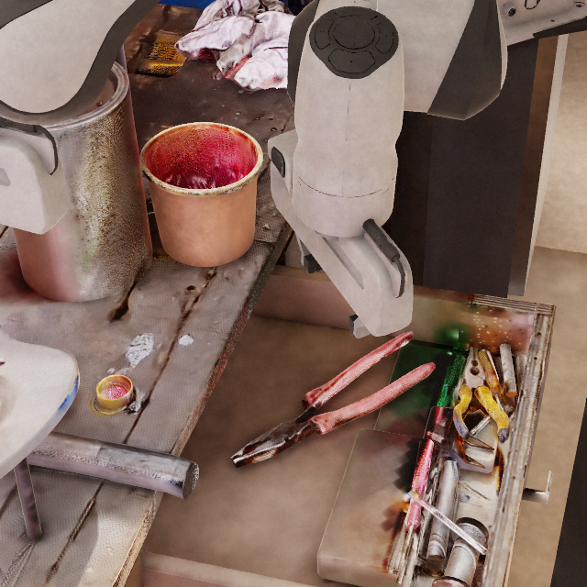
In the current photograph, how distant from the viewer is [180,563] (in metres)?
1.044

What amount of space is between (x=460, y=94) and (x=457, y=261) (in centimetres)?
80.3

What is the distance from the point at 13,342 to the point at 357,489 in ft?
1.222

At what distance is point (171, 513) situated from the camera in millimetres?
1162

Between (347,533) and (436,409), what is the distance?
6.97 inches

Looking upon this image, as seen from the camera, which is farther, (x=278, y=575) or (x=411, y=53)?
(x=278, y=575)

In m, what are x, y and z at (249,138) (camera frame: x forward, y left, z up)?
(1.256, 0.044, 0.155)

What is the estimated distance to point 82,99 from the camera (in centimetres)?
81.7

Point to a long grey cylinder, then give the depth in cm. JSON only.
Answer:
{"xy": [71, 452], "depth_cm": 104.9}

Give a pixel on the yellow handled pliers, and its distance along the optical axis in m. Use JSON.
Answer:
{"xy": [473, 382], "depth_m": 1.245}

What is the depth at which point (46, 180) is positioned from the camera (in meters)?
0.927

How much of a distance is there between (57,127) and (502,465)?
51.8 centimetres

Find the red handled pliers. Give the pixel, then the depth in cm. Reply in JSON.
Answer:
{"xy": [258, 449], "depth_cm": 119.9}

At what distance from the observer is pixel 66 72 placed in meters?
0.794

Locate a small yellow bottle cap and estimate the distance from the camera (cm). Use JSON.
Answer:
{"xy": [108, 393], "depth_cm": 112.9}

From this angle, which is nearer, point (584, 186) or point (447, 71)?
point (447, 71)

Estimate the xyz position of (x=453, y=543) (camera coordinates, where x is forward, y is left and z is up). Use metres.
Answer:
(1.124, -0.144, -0.225)

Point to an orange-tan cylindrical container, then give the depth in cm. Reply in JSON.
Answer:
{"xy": [214, 228], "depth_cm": 122.7}

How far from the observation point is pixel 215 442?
122.5cm

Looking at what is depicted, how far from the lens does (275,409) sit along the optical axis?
49.42 inches

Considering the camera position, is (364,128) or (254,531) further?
(254,531)

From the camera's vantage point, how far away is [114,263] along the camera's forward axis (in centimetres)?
121.5
